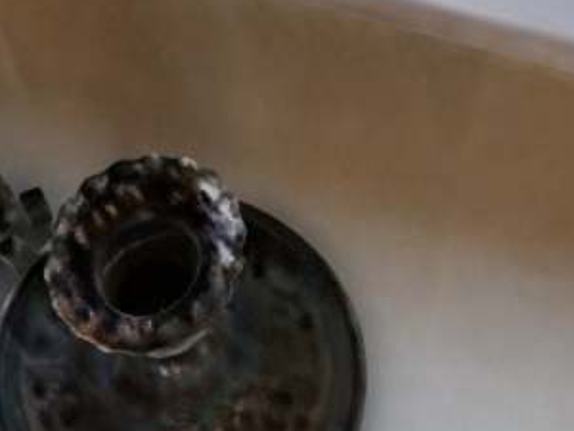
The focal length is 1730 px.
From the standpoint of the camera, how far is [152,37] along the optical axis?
463 mm

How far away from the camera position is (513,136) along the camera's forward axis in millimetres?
454

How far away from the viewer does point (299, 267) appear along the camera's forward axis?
432 mm

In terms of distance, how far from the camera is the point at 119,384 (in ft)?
1.335

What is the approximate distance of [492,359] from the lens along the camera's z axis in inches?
17.03

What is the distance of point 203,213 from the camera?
0.352m

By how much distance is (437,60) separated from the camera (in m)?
0.461

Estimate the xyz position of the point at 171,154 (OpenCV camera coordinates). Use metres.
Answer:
(-0.030, -0.016, 0.451)

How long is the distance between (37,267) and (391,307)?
90 millimetres

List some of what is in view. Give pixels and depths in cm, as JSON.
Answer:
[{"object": "dark metal candle holder", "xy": [142, 382], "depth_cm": 39.7}]

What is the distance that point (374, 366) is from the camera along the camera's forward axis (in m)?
0.432

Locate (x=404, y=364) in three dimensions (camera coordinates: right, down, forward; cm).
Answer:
(2.9, 3.7, 43.2)
